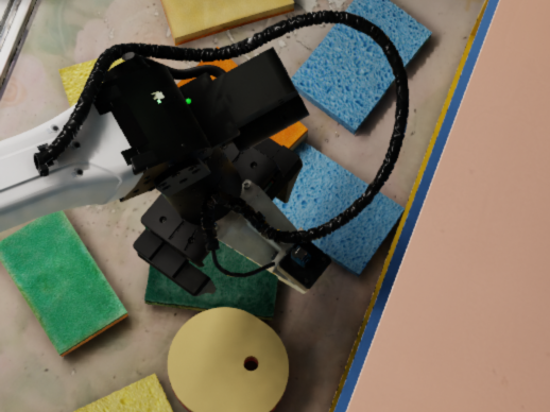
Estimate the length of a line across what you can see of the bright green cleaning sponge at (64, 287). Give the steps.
Actual size ≈ 11.7 cm
Endpoints: (25, 225), (95, 336)
Size in the image = √((95 - 25)² + (336 - 225)²) = 131 px
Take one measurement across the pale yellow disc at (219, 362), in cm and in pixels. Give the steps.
Actual size ≈ 10.7 cm
Endpoints: (176, 333), (279, 402)
Size in the image = √((279 - 176)² + (402 - 333)²) = 124 px
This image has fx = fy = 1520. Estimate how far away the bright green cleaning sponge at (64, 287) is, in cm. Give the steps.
Distance = focal length · actual size / size in the image = 1520 · 11.7 / 131 = 135.8 cm
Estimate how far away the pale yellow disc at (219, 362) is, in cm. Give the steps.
Distance = focal length · actual size / size in the image = 1520 · 10.7 / 124 = 131.2 cm
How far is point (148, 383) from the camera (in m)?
1.330
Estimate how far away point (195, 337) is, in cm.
132.1
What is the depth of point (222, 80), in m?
1.073
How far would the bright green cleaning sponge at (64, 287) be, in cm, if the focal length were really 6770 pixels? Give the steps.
Distance = focal length · actual size / size in the image = 6770 · 11.7 / 131 = 604.6 cm
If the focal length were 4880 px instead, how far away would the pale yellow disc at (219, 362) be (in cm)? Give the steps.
Distance = focal length · actual size / size in the image = 4880 · 10.7 / 124 = 421.1 cm
